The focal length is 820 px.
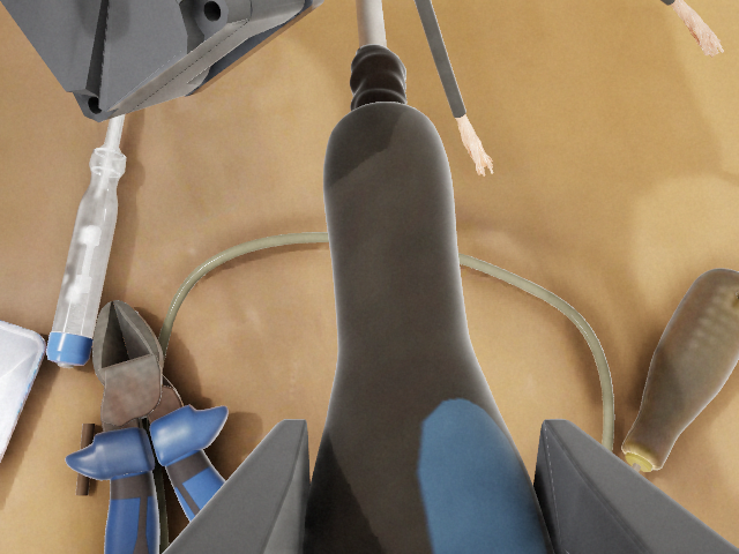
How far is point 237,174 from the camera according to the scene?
29.3 centimetres

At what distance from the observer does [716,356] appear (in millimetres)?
276

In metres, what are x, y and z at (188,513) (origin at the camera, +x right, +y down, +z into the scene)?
(-0.056, 0.073, 0.252)

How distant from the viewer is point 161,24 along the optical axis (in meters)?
0.086

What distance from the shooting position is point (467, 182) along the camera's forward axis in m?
0.305

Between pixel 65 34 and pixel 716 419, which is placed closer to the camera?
pixel 65 34

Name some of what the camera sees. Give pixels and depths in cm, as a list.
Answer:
- blue handled cutting pliers (135, 519): 24.8 cm
- clear tester screwdriver (75, 342): 26.2 cm
- short black wire (472, 147): 24.4 cm
- long cable (606, 420): 28.4 cm

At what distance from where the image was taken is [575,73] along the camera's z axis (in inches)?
12.55

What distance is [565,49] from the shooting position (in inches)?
12.59

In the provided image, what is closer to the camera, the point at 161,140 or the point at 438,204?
the point at 438,204

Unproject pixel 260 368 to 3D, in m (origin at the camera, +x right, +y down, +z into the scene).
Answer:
(-0.038, 0.032, 0.282)

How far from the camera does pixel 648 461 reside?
0.887 ft

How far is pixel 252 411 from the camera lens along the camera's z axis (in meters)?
0.280

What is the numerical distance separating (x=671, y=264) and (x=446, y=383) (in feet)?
0.808

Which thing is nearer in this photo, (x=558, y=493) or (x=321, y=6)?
(x=558, y=493)

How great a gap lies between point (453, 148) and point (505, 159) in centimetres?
2.0

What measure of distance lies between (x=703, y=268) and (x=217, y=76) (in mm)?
251

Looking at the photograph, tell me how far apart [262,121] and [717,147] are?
17.8 cm
